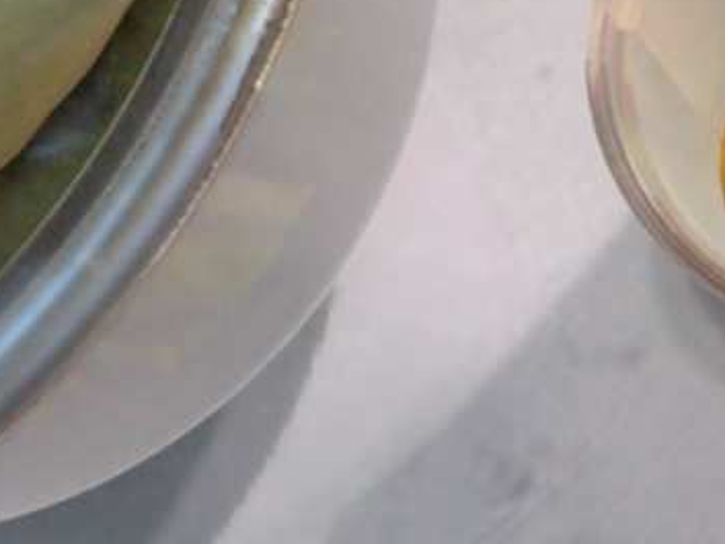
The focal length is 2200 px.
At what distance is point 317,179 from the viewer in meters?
0.48

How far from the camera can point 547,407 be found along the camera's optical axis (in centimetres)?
63.0

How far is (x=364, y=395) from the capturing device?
64.2cm

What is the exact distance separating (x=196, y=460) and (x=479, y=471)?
0.279 ft

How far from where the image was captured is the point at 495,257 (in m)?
0.64

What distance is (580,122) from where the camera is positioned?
638mm

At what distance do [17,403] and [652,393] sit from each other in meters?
0.30

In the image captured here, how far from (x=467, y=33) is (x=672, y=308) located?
101mm

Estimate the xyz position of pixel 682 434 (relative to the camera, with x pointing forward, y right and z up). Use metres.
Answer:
(0.621, 0.090, -0.046)

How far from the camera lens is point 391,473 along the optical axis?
63.8 cm

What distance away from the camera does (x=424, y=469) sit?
63.6 cm

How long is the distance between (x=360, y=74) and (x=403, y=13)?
0.03 m

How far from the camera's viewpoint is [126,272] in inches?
13.74

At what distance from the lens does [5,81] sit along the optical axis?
2.081 feet

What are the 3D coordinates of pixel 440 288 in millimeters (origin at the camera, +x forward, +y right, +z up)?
(641, 23, -5)

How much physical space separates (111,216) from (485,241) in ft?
0.99

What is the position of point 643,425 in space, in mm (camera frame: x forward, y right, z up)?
(623, 80, -44)

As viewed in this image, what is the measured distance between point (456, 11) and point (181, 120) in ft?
1.02
